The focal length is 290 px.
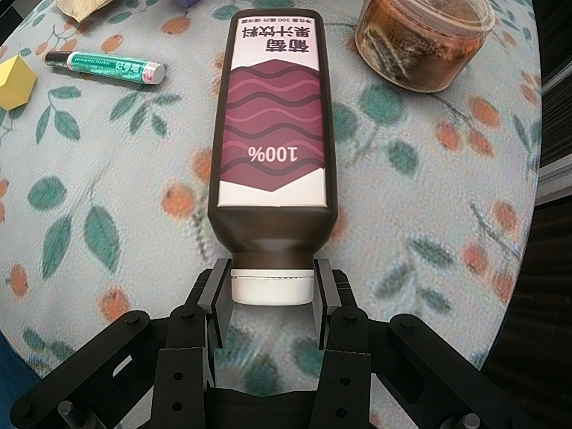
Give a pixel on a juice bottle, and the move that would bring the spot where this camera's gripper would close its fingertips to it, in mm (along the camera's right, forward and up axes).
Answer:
(261, 201), offset (-4, -16, 36)

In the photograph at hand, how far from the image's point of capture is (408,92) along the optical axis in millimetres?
175

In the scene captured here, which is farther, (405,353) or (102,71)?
(102,71)

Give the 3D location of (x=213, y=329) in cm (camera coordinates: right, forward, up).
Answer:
(-2.6, 9.5, -4.1)

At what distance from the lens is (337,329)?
0.08 metres

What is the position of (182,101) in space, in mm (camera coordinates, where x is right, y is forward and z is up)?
(-68, 170, 74)

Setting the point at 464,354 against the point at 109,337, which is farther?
the point at 464,354

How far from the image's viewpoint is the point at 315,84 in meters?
0.12

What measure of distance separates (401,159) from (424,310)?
0.300 feet

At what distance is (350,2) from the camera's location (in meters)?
0.19

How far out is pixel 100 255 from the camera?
149 millimetres

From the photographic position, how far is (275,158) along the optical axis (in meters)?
0.11

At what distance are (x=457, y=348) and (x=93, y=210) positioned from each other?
0.793 ft

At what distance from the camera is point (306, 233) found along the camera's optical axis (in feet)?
0.37

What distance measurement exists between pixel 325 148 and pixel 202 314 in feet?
0.26

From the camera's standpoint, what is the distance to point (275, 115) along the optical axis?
0.389ft

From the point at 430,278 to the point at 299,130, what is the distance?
0.11 m

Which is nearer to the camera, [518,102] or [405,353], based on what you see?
[405,353]
